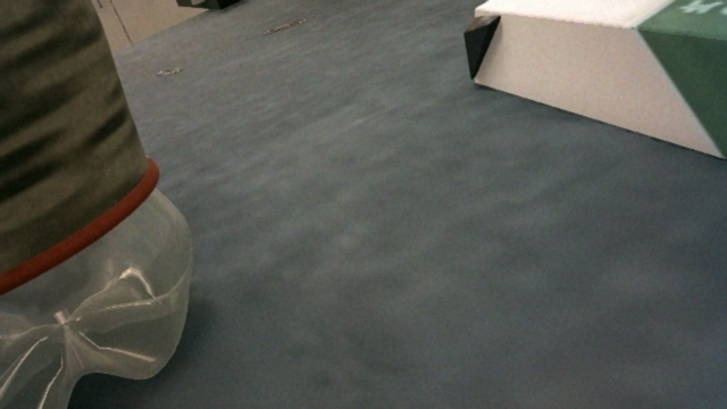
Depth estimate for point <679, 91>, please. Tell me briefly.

Point <679, 91> sits about 16.8 cm away.

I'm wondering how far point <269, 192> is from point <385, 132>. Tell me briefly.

Best guess: 3.9 cm.

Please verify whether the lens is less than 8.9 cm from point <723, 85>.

no

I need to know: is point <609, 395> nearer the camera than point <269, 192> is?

yes

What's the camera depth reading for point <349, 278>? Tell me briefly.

I'd estimate 17.4 cm.

